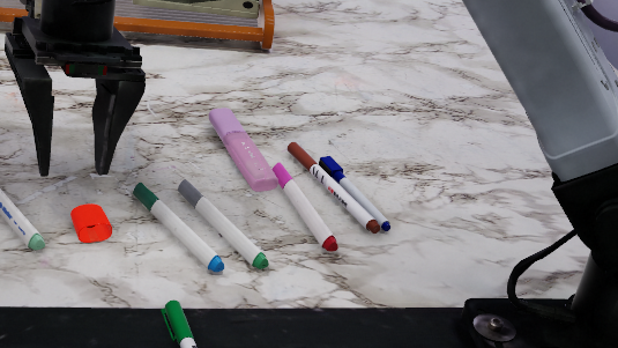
Question: In this picture, how far from the camera is the red-orange highlighter cap @ (89, 228)? Roughly is fine.
Answer: around 29 inches

Question: Give me the range from the camera to the green capped white pen @ (179, 229). Roughly is fine.
Answer: around 29 inches

Question: camera to the brown capped white pen @ (354, 206) distance pls
Roughly is fine.
Answer: around 31 inches

Question: Please estimate how far the brown capped white pen @ (354, 206) lies from the green capped white pen @ (179, 229). Roughly is fine.
Answer: around 6 inches

Question: Based on this photo, what's the distance between the red-orange highlighter cap @ (89, 228) and the point at (449, 264)? Roughly is fine.
Answer: around 11 inches

Question: Determine whether the point at (324, 263) is positioned farther from the camera than the point at (232, 67).
Answer: no

